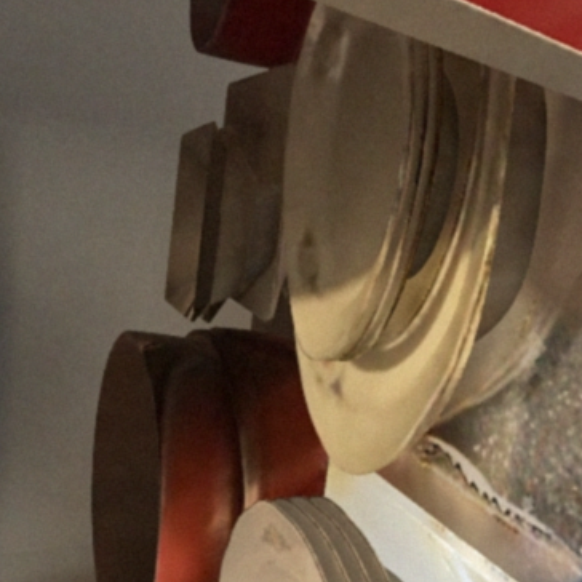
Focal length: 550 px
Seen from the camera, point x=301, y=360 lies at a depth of 36.2 cm.
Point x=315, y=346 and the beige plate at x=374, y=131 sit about 11.6 cm from each other.
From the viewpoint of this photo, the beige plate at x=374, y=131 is 28.9 cm away.
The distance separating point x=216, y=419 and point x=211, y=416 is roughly 0.4 cm.
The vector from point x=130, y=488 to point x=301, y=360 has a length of 28.1 cm.
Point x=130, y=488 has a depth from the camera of 54.1 cm.
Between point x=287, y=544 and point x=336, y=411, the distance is 8.3 cm.
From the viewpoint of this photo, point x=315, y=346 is 29.3 cm away.
